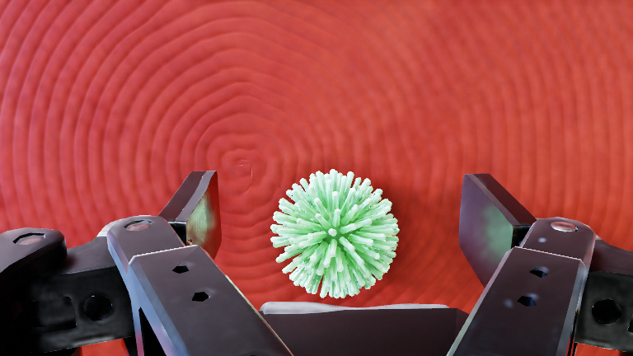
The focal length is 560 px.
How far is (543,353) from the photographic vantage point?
0.063 metres

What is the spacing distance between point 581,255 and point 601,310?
2.0 cm

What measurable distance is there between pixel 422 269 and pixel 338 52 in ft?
0.247

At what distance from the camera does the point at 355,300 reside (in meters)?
0.184

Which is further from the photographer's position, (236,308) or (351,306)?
(351,306)

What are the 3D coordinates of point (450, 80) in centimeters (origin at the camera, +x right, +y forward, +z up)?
(4.2, 17.6, 3.1)

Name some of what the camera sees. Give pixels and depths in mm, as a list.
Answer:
- green spiky ball [330, 248]: 149 mm

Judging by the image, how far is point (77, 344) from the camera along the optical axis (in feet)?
0.341

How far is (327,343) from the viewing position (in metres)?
0.076

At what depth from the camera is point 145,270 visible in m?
0.080

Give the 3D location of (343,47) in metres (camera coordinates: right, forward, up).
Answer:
(0.008, 0.174, 0.041)

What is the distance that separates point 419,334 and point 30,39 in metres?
0.157

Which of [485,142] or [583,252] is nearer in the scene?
[583,252]

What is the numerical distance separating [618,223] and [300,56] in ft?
0.381

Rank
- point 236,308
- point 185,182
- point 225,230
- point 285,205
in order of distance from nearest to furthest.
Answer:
point 236,308 → point 185,182 → point 285,205 → point 225,230

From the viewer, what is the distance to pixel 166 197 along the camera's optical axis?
18.0cm

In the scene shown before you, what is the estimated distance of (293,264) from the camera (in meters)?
0.154

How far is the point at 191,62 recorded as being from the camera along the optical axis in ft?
0.575
